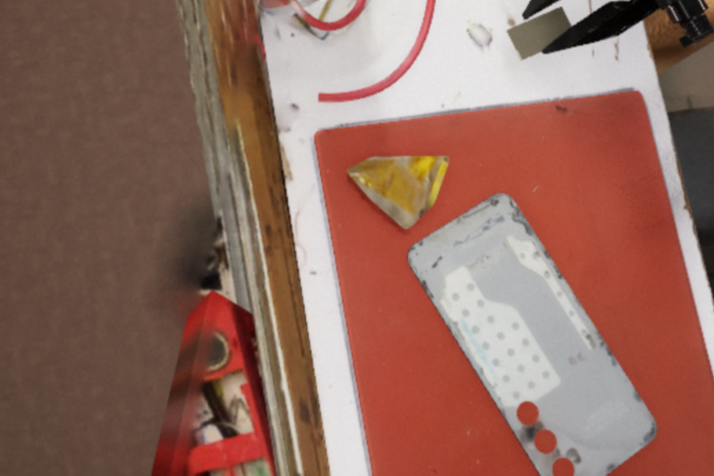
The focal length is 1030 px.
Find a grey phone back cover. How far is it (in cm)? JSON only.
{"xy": [496, 297], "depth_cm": 57.4}
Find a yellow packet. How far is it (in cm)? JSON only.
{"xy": [399, 197], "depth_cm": 57.2}
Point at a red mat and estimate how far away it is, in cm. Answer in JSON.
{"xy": [593, 203], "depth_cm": 60.0}
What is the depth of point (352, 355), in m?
0.553
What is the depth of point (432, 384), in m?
0.556
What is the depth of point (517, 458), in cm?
55.5
